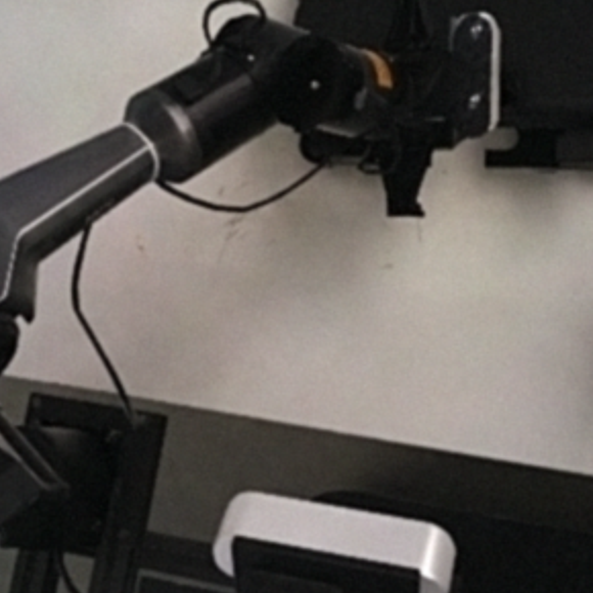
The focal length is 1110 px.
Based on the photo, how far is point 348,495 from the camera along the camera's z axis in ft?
4.857

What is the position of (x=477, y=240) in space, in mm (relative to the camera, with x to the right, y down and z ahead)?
(151, -47, 921)

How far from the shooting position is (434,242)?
929mm

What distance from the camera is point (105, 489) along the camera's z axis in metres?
0.928

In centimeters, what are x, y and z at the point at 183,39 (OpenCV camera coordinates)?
(-10.5, -23.8, 101.9)

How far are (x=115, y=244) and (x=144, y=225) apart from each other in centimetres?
3.1

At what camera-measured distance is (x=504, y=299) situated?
0.907 meters

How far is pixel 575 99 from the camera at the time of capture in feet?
2.631

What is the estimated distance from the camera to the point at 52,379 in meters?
0.988

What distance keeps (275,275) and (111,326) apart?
0.504 ft

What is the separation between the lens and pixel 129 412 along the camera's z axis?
652 mm

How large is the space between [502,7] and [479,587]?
819mm

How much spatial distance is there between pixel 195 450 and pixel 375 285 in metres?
0.849

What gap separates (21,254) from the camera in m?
0.556

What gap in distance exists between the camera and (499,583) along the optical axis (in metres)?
1.412

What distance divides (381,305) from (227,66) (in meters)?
0.351

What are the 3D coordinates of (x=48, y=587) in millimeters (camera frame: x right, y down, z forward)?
(-216, 253, 986)
